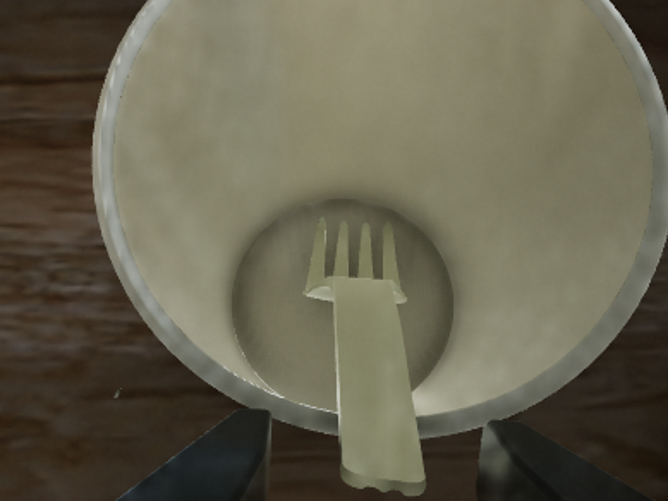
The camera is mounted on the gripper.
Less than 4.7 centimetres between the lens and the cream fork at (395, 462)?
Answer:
no
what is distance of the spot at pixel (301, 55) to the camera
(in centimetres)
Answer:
around 18.2 centimetres
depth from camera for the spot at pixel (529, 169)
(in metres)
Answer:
around 0.182 metres
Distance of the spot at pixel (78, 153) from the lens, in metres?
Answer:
around 0.255 metres
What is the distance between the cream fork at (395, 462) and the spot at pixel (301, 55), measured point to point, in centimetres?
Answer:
around 10.5 centimetres
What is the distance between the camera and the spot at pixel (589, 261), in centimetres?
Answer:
around 15.3 centimetres
